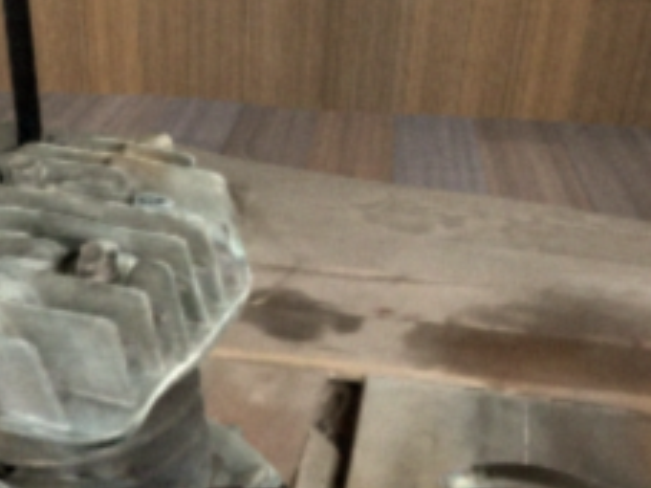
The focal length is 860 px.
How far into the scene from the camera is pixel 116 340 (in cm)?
20.7

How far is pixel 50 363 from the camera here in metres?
0.21

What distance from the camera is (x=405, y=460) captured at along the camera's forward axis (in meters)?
1.61

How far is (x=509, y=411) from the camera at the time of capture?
5.753ft

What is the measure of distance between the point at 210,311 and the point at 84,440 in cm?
6.0

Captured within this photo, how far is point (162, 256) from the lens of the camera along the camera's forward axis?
0.781 feet

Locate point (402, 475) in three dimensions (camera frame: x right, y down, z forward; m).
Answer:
(0.136, 0.423, 1.573)

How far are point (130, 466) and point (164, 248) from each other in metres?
0.07

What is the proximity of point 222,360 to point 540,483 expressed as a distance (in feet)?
5.22

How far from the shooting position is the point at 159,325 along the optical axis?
0.765 feet

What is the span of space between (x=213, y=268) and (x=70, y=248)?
43mm

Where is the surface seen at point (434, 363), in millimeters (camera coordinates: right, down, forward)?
(231, 262, 1890)

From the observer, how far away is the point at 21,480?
245 mm

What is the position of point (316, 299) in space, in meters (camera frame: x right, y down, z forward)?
(-0.028, 0.140, 2.117)

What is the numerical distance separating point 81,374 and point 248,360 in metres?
1.67

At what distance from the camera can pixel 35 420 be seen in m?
0.21

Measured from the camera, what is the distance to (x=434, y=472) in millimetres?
1583
